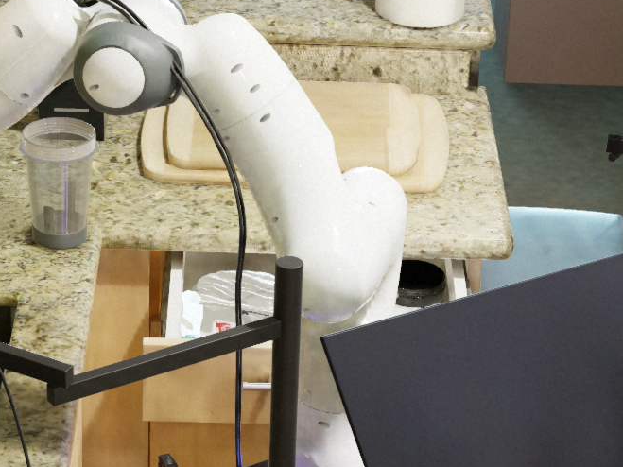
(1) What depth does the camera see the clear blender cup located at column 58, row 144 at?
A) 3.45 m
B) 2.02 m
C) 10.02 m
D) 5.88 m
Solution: A
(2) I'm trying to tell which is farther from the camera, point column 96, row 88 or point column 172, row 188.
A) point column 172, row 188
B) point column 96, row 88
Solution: A
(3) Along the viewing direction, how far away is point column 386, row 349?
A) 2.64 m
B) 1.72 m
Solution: A
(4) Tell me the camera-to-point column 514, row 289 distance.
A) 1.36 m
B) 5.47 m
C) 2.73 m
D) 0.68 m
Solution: C
